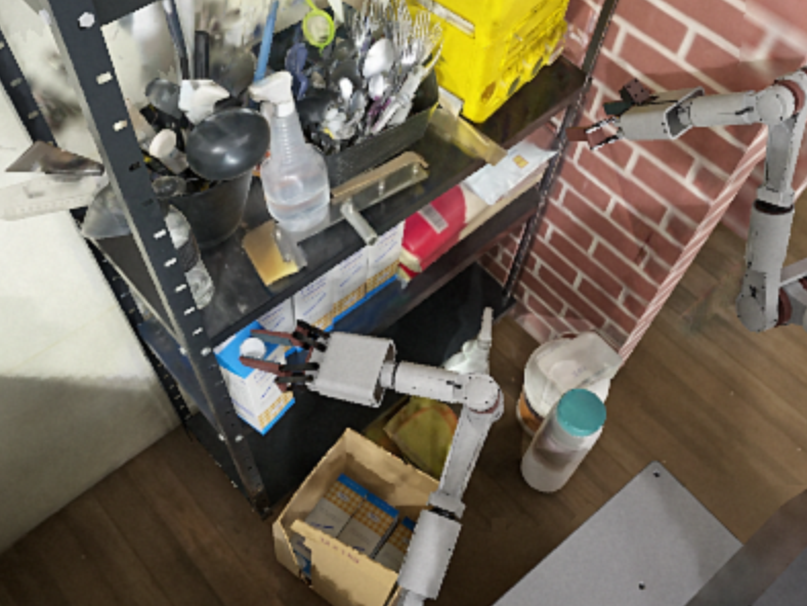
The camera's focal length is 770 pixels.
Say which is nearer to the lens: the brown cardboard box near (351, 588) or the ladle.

I'd say the ladle.

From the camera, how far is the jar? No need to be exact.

5 feet, roughly.

